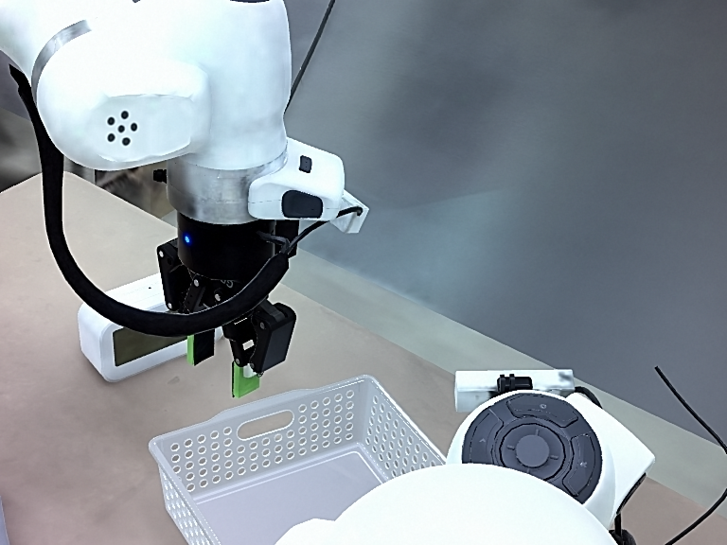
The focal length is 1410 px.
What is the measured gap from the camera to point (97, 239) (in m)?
1.530

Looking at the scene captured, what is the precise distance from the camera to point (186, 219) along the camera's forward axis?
104.9cm

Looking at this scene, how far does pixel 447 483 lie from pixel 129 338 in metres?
0.956

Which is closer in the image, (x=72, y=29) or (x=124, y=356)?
(x=72, y=29)

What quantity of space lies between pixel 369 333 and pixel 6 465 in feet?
1.270

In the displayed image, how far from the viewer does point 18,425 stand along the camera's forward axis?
1.282 metres

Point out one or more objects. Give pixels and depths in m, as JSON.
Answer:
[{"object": "white basket", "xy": [321, 495], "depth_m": 1.232}]

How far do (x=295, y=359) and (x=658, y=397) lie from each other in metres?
1.542

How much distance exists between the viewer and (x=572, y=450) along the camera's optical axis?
68.2 cm

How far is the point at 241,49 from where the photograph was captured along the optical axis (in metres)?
0.950

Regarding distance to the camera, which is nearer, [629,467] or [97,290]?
[629,467]

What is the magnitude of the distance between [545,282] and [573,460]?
2.413m

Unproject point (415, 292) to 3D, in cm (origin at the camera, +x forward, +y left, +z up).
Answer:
(300.9, -11.0, -4.3)

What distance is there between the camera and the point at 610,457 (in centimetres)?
69.4

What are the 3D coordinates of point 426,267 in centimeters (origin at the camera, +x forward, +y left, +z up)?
(308.9, -13.8, 1.1)

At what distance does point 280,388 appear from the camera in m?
1.349

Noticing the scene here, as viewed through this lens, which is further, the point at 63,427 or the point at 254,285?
the point at 63,427

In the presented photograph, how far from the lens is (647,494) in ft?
4.147
